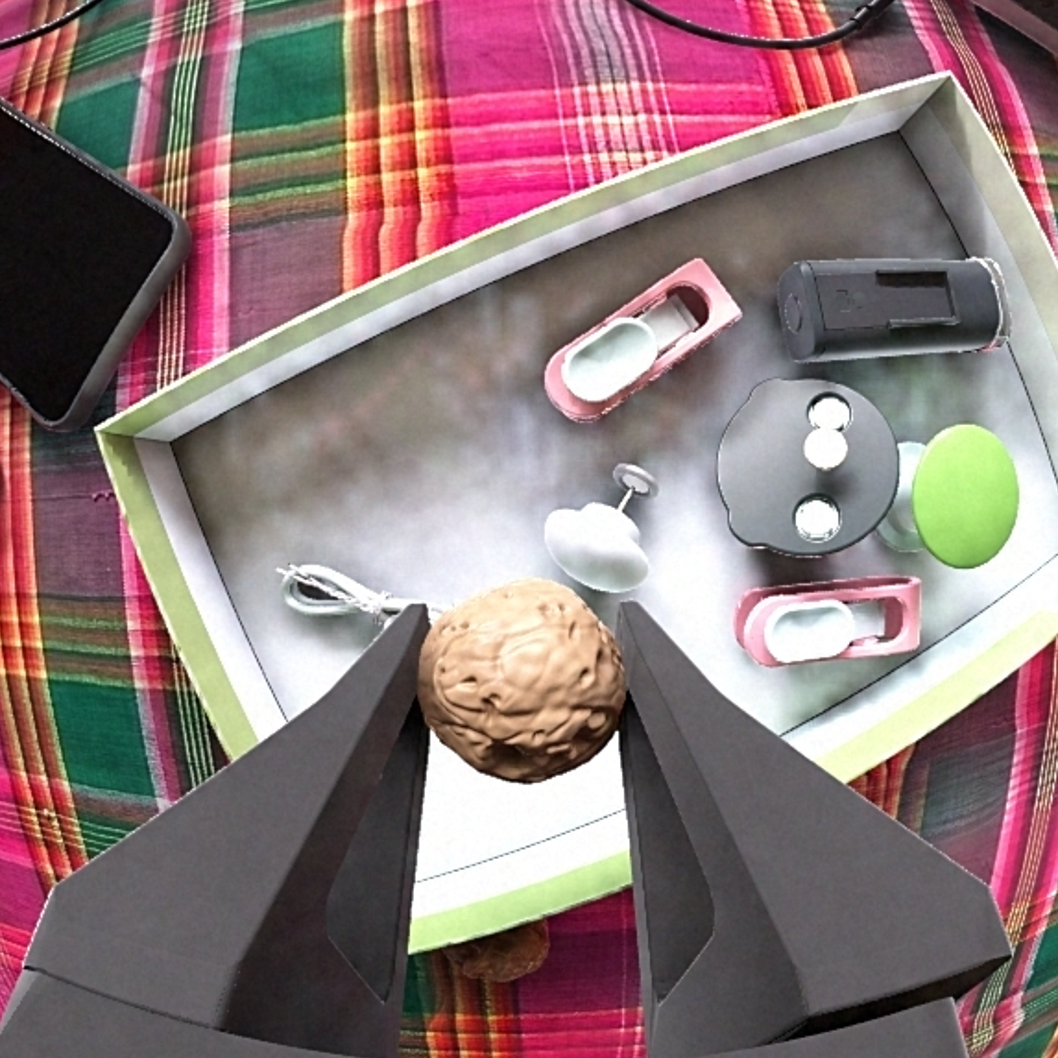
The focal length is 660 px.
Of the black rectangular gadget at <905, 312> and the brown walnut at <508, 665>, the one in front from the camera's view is the brown walnut.
